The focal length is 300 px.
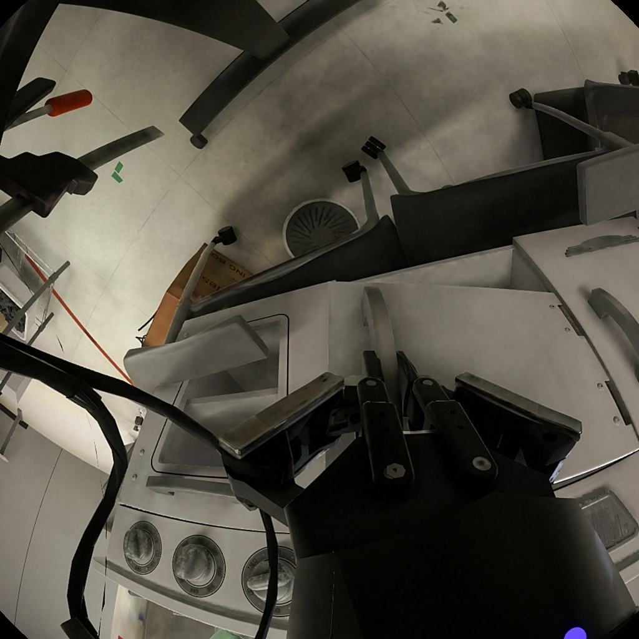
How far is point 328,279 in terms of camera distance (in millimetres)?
448

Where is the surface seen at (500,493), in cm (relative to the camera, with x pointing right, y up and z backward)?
(3.1, -3.0, -3.8)

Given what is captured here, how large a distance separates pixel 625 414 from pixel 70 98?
55.3 centimetres

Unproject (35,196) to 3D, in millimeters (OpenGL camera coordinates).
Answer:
(-172, 74, -110)

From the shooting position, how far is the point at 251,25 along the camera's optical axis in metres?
0.286

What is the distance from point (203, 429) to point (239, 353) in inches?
6.52

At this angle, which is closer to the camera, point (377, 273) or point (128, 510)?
point (128, 510)

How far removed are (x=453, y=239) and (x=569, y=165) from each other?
0.750ft

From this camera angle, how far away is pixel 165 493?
0.747 ft

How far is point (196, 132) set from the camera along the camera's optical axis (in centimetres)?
60.3

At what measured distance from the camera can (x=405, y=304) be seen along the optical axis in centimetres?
23.1

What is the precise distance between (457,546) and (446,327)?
0.644ft

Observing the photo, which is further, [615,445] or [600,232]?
[600,232]

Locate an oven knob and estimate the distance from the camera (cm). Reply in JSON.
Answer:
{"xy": [186, 565], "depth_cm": 16.2}

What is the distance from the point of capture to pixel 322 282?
1.479 ft

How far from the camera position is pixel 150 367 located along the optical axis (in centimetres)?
30.9

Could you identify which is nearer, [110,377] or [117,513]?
[110,377]

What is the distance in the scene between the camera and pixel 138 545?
18.5 cm
